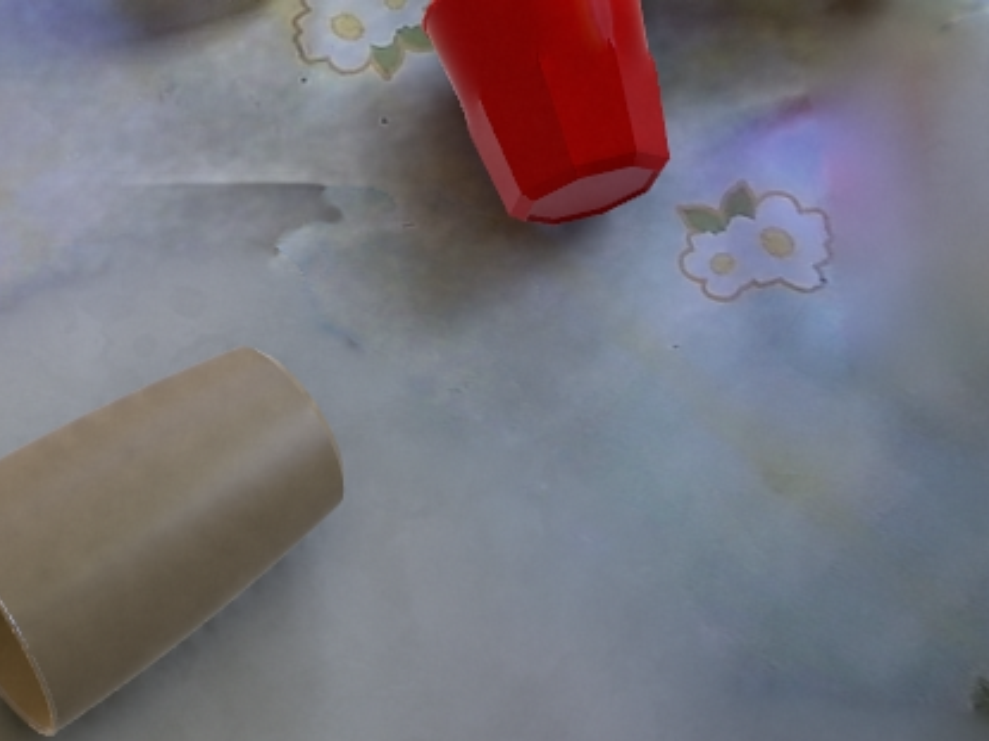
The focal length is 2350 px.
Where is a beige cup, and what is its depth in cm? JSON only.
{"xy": [51, 553], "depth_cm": 58.9}
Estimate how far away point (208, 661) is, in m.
0.650
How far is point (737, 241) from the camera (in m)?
0.701
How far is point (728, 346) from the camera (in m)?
0.689
